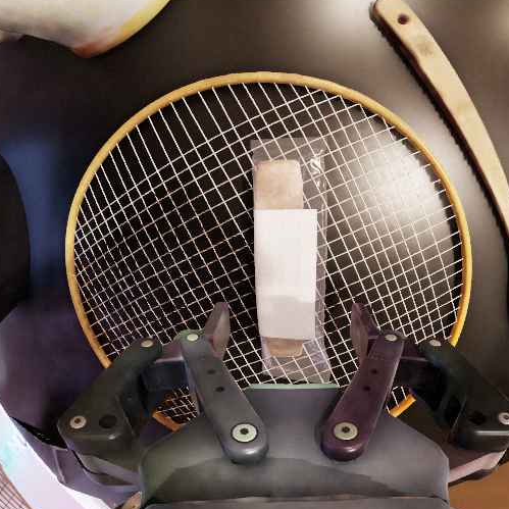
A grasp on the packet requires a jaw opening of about 3.8 cm.
